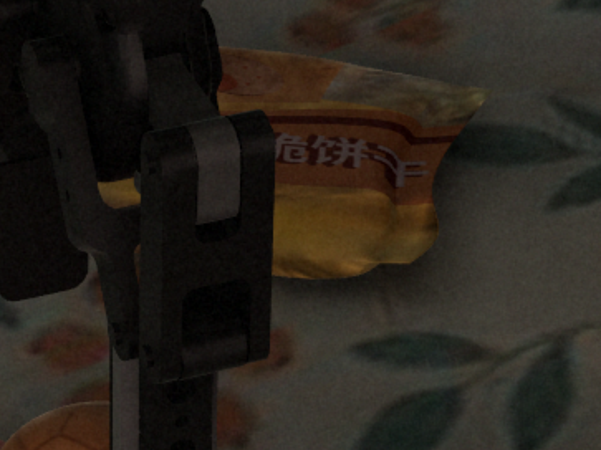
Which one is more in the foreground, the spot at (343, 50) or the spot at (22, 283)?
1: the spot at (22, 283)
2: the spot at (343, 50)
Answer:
1
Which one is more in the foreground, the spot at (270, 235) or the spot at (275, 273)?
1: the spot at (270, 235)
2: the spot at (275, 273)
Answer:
1
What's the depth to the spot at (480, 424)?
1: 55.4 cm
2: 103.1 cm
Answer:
2
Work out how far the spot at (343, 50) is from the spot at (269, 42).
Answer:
2.1 cm.
